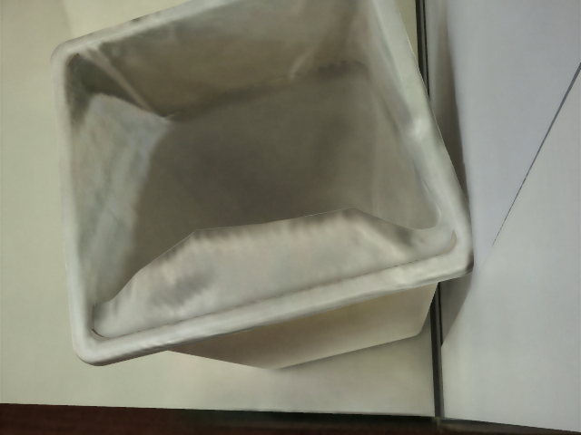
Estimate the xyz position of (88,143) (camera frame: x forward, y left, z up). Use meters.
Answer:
(0.689, 0.240, 0.088)

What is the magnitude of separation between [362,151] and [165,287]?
0.501m

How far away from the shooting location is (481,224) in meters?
0.467

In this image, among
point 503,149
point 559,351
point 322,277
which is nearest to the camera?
point 559,351

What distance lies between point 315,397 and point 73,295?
69.6cm

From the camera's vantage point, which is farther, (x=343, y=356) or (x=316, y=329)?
(x=343, y=356)

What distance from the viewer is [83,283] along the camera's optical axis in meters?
0.599

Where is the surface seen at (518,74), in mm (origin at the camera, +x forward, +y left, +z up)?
(301, -118, 74)

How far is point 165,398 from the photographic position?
122.8 centimetres

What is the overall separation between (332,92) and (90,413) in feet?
2.863

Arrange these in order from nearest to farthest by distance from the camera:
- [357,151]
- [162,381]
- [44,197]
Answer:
[357,151] → [162,381] → [44,197]

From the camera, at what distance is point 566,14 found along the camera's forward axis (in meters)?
0.213

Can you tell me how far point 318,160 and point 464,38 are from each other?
0.499 meters

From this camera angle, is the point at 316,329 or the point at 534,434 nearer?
the point at 316,329

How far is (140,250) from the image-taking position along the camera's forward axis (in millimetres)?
736

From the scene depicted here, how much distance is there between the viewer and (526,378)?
30.9cm

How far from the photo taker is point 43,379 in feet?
4.249

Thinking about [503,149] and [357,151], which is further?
[357,151]

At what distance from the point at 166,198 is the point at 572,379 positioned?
72.7 centimetres

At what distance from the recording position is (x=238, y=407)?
3.912 feet

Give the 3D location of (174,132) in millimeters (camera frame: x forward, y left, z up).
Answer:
(885, 177, 130)

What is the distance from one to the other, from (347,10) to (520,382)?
531 millimetres

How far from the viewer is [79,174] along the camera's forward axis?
2.133ft
